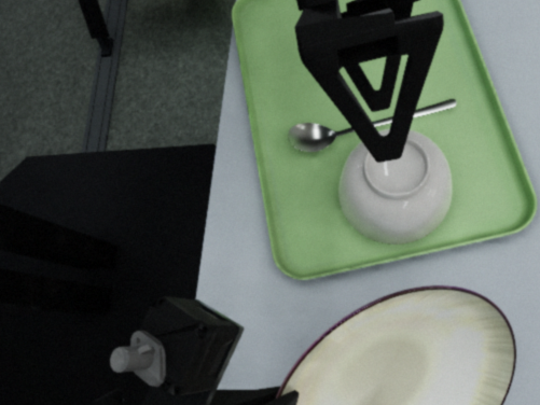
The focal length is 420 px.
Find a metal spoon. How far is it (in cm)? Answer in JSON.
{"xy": [313, 134], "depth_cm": 46.8}
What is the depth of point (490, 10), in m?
0.477
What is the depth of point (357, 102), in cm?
22.3
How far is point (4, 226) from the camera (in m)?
0.638
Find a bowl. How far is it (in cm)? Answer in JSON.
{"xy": [425, 197], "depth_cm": 37.3}
